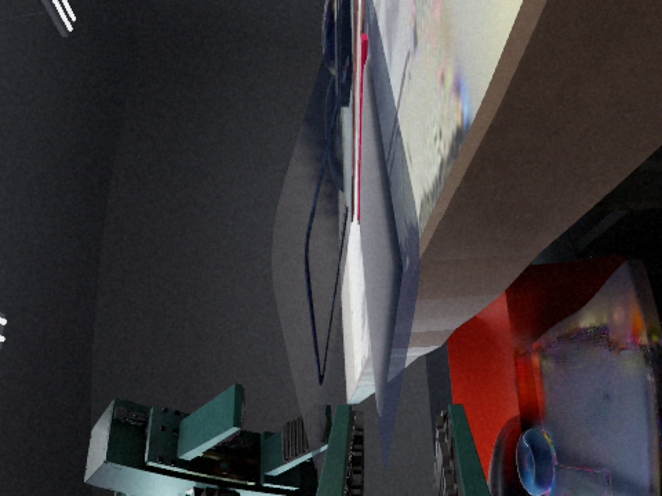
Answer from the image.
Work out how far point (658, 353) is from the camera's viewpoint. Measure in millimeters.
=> I'd estimate 466 mm.
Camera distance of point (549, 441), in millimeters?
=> About 735 mm from the camera.
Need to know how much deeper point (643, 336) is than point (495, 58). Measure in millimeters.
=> by 416 mm
